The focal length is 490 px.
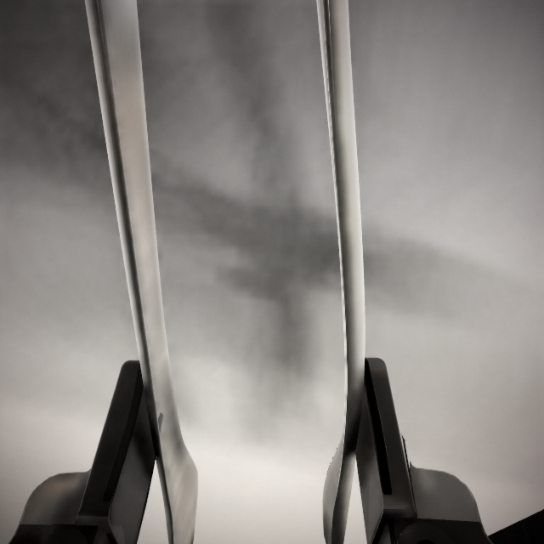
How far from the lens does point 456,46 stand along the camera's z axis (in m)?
0.115

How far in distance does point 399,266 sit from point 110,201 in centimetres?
9.4

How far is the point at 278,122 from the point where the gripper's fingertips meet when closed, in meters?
0.065

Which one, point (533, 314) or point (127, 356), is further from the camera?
point (127, 356)

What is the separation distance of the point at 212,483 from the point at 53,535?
0.204 metres

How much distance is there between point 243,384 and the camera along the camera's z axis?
0.695ft

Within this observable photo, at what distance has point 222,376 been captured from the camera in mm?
208

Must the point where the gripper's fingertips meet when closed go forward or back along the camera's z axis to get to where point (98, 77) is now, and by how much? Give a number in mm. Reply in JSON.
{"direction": "back", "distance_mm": 69}

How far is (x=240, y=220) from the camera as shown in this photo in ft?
0.494

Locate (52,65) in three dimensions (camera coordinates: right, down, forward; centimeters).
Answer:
(-5.3, -5.0, 11.9)

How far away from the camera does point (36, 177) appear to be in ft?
0.461

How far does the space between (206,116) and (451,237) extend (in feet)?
0.273

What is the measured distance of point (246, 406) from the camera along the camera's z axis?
22.4cm

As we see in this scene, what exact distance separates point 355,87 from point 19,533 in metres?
0.120

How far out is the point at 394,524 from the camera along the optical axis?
3.65 inches

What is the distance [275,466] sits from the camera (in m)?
0.265

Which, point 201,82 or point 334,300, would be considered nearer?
point 201,82

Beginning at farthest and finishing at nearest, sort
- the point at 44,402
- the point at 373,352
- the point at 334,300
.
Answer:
1. the point at 44,402
2. the point at 373,352
3. the point at 334,300

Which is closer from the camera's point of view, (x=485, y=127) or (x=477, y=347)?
(x=485, y=127)

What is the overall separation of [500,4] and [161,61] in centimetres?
7.8

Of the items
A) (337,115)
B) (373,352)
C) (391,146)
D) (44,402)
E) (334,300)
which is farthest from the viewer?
(44,402)

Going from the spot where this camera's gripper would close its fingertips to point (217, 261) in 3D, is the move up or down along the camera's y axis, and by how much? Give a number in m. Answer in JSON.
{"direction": "up", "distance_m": 0.030}

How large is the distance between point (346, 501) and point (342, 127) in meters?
0.113

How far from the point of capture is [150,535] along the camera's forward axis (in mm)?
342

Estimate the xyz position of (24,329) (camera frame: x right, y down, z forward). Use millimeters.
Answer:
(-94, 22, 188)

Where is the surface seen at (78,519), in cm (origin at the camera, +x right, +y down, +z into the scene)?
(-3.6, 4.6, 9.2)

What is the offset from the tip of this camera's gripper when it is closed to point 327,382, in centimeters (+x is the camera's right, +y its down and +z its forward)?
(2.8, 2.1, 8.3)
